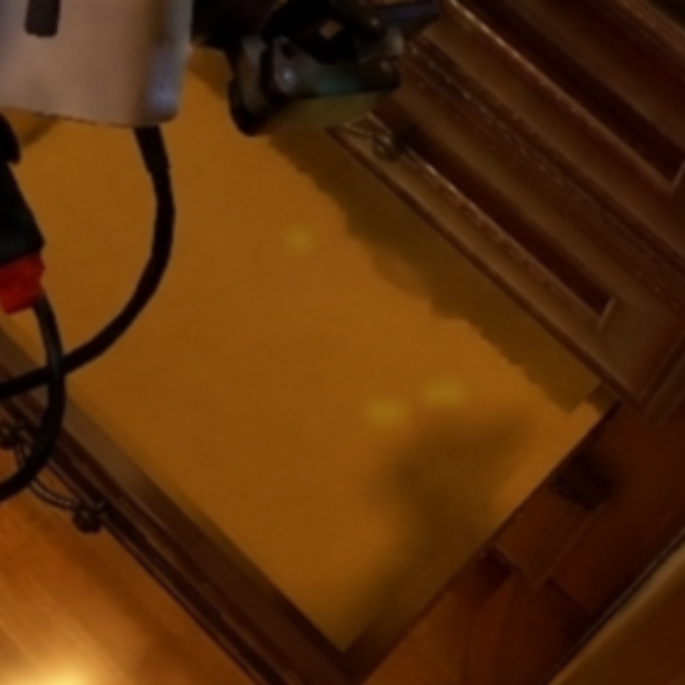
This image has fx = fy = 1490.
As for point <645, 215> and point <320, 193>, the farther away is point <320, 193>.
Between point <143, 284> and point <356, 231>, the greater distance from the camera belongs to point <356, 231>.
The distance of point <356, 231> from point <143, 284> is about 600 mm.
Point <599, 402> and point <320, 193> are 259 mm apart.
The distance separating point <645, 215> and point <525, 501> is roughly 270 mm.
